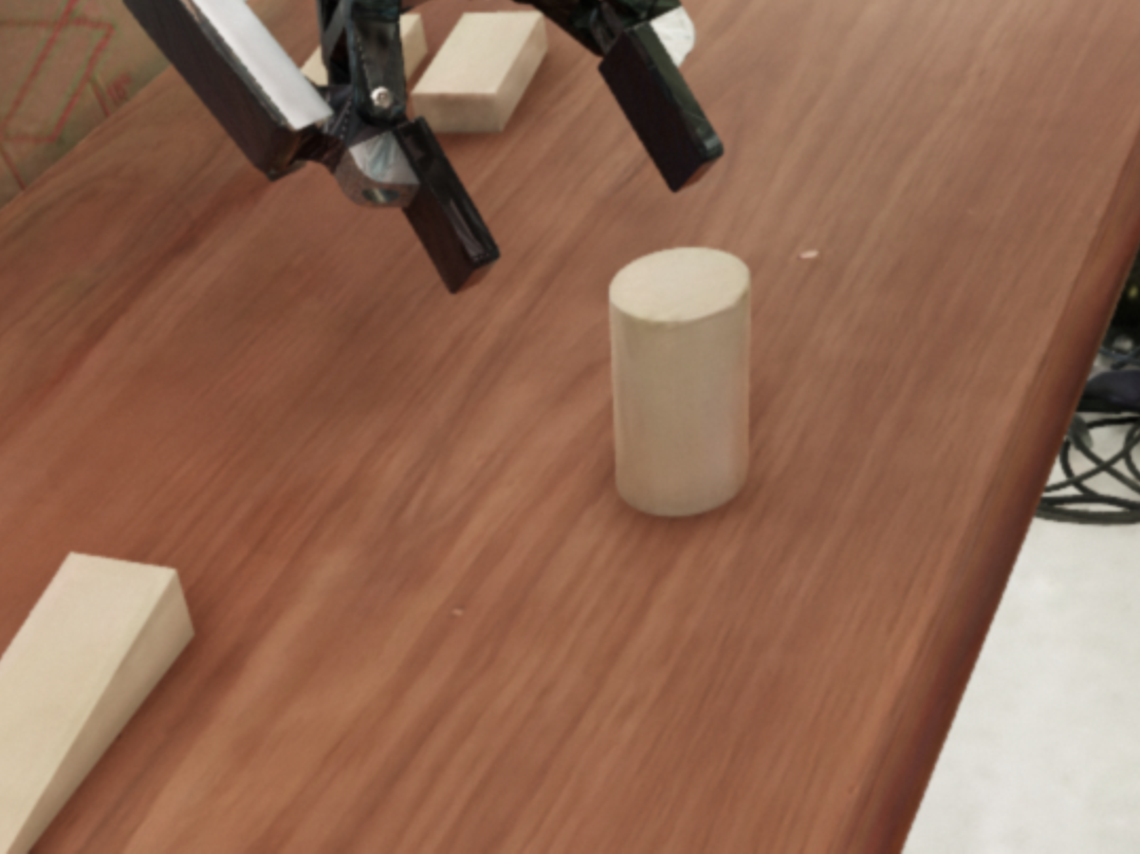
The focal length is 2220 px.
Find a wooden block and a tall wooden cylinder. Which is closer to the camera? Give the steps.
Wooden block: at (472, 81), depth ≈ 70.0 cm
Tall wooden cylinder: at (667, 421), depth ≈ 49.8 cm
Depths: 49.8 < 70.0
Closer: tall wooden cylinder
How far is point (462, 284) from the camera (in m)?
0.506
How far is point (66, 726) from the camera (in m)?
0.470
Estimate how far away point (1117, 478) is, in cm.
169.2
